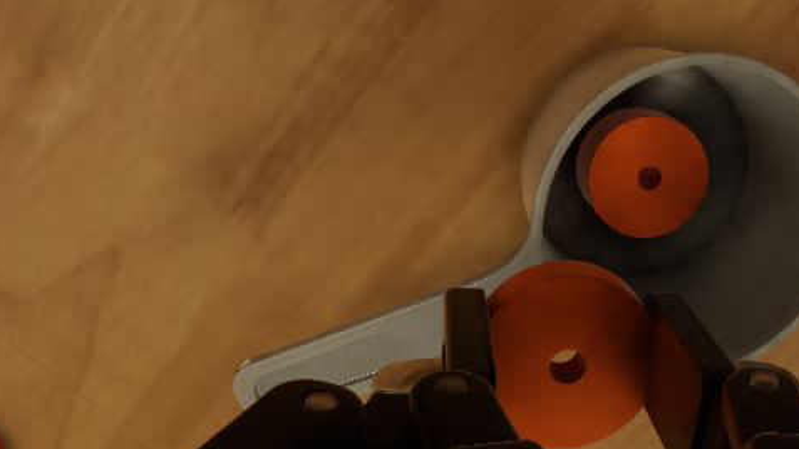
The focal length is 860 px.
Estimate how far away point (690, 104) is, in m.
0.258
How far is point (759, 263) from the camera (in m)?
0.244
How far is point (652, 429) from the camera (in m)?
0.293
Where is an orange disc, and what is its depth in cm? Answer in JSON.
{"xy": [677, 146], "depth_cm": 23.9}
